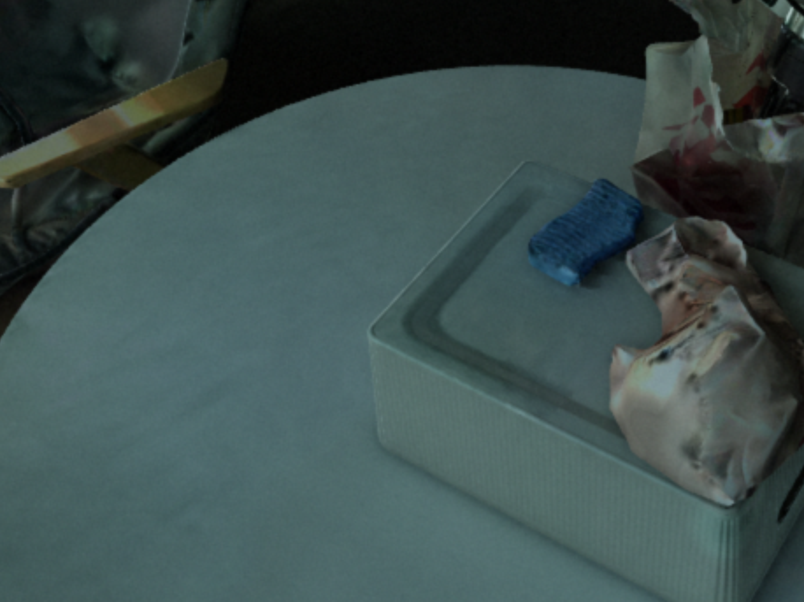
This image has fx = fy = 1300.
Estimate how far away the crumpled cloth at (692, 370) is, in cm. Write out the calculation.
Physical size ≈ 16.0 cm
Endpoints: (614, 419), (784, 314)
Size in the image = sqrt((784 - 614)^2 + (419 - 314)^2) = 200 px
Depth = focal length * physical size / size in the image = 1300 * 16.0 / 200 = 104.0 cm
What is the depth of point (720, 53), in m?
1.343
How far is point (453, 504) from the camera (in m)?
1.181
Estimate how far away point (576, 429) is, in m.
1.041
